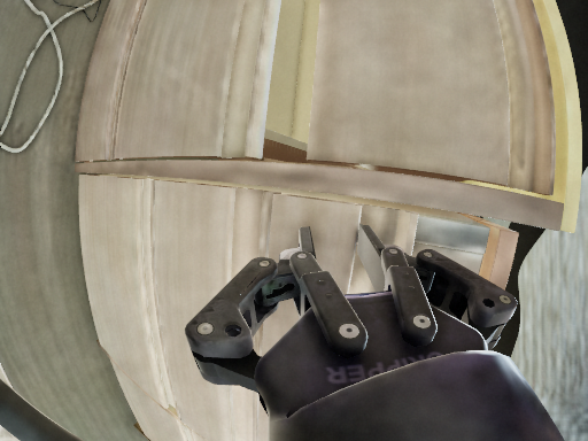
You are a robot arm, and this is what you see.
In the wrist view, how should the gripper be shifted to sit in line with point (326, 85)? 0.001 metres to the left, 0.104 metres up
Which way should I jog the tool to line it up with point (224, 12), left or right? Left
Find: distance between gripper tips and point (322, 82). 0.118 metres
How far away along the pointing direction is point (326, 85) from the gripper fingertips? 0.047 metres
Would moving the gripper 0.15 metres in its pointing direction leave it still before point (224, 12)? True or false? False
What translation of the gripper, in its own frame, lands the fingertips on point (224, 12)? 0.096 metres to the left, 0.199 metres up, 0.115 metres forward
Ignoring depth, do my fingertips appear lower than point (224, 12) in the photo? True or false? True
